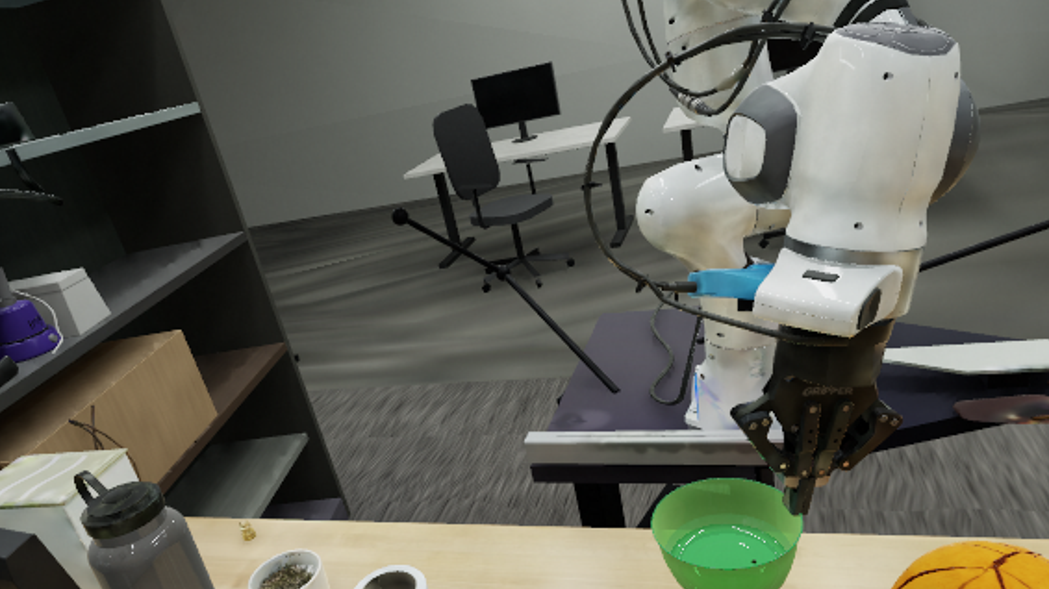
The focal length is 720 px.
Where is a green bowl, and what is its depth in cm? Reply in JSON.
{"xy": [712, 526], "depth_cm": 65.2}
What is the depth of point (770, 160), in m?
0.503
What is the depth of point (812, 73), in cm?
47.1
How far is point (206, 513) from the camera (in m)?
2.193
